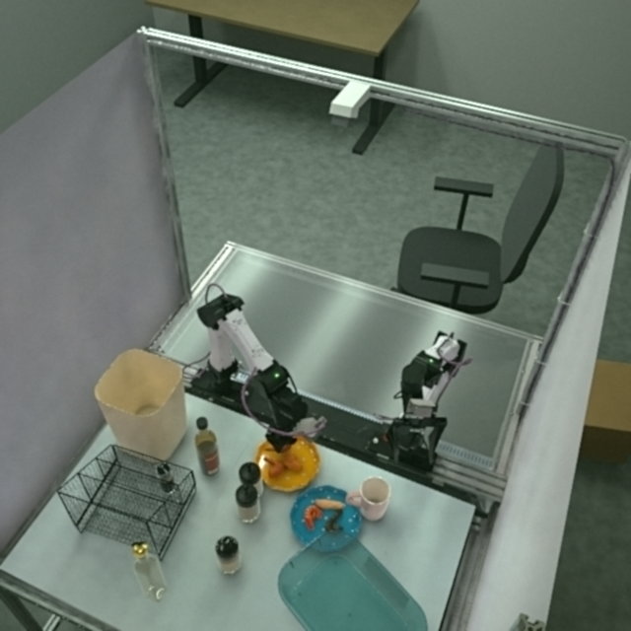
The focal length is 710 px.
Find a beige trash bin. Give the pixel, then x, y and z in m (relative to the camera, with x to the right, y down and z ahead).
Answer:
(143,381), at (-0.520, 0.198, 2.142)

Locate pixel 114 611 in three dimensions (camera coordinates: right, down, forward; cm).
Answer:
(-51.0, 75.3, 180.4)

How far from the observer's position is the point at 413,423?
5.991 feet

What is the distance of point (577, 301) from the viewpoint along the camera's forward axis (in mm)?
1706

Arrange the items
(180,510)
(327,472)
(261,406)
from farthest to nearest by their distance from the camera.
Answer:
(261,406)
(327,472)
(180,510)

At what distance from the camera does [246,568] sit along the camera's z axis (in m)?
1.89

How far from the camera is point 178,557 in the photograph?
190.2cm

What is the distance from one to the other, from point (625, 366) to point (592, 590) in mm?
957

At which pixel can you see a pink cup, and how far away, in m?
[372,497], 2.014 m

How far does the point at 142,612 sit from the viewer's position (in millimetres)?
1803

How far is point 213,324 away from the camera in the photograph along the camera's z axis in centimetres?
197.1

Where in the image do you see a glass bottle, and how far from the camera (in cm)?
(151, 588), 174.6 cm

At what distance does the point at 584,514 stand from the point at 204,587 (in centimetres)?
170.1

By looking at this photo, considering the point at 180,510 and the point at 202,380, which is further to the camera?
the point at 202,380

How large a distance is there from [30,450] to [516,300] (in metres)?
2.53

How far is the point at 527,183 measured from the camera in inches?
114.52

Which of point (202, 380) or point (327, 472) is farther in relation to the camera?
point (202, 380)

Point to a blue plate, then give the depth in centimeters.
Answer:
(303,502), 200.6 centimeters

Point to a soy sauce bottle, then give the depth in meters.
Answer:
(207, 438), 1.940 meters

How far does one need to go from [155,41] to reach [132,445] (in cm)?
110.8

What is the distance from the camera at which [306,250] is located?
3.88m

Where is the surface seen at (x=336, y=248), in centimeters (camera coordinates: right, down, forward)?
(11.6, -36.5, 389.1)
